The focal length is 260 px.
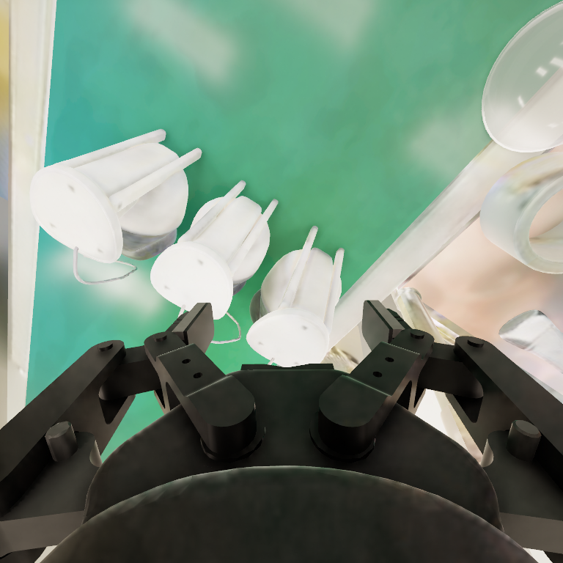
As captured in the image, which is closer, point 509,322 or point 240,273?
point 240,273

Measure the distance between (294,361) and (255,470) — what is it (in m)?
0.228

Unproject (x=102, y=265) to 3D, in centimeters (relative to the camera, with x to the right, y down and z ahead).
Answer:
(-27.8, -2.6, 40.3)

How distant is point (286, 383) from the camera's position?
0.078 m

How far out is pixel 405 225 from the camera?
30.6 centimetres

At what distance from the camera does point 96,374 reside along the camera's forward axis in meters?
0.083

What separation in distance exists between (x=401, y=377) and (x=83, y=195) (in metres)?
0.224

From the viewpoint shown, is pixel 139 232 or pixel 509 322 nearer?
pixel 139 232

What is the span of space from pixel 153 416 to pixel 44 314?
1.021 feet

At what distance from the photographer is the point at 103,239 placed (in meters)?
0.209

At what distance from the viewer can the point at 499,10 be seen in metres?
0.212

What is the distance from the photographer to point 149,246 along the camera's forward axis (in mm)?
298

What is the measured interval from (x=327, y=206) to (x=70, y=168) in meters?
0.238

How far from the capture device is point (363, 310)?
0.145 meters

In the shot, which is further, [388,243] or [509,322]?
[509,322]

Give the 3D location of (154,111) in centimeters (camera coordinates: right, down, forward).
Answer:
(-14.0, -18.7, 28.6)

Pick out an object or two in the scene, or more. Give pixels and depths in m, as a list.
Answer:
- grey flared strip [545, 339]: 0.346 m

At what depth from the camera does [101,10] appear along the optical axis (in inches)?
9.84
